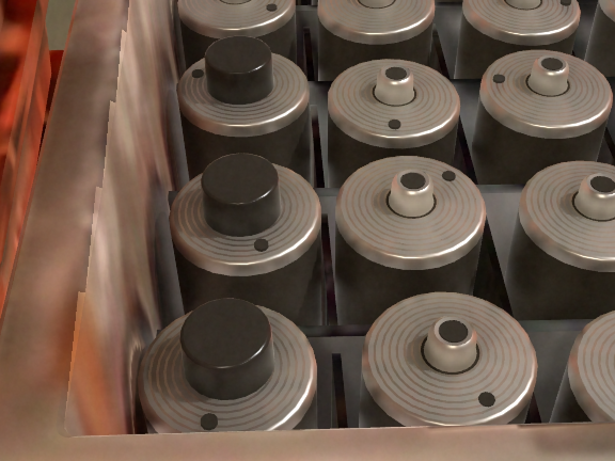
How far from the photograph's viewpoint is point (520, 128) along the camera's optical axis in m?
0.231

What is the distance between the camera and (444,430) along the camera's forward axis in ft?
0.403

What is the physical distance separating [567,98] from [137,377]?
0.128 m

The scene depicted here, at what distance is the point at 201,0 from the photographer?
0.269m

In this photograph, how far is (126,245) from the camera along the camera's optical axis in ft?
0.578

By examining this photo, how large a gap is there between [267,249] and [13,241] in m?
0.338

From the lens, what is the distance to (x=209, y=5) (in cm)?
26.7

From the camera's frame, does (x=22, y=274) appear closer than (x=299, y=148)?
Yes

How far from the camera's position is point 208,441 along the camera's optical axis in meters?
0.122

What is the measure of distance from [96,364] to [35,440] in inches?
0.96

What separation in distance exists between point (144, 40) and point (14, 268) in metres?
0.085

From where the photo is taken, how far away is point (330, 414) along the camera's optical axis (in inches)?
8.83

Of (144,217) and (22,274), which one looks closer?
(22,274)

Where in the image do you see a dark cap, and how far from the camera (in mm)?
[238,81], 229 mm

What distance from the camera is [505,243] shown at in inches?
9.75

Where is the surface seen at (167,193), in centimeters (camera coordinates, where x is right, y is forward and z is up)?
(-3.5, 23.4, 0.9)

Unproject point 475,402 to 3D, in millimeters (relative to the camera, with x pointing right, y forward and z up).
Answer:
(31, 170, -32)

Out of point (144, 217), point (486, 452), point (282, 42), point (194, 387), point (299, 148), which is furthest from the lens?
point (282, 42)
